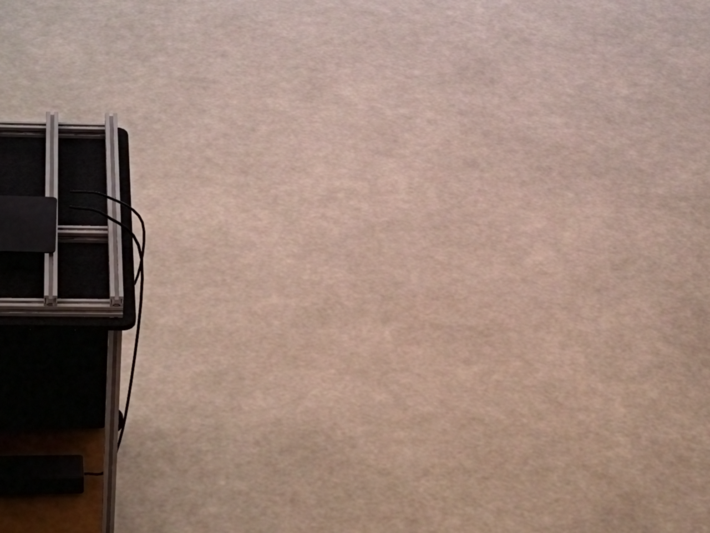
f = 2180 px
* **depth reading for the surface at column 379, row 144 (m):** 4.75
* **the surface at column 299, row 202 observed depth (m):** 4.54
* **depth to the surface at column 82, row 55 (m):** 4.93
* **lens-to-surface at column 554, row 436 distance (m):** 4.00
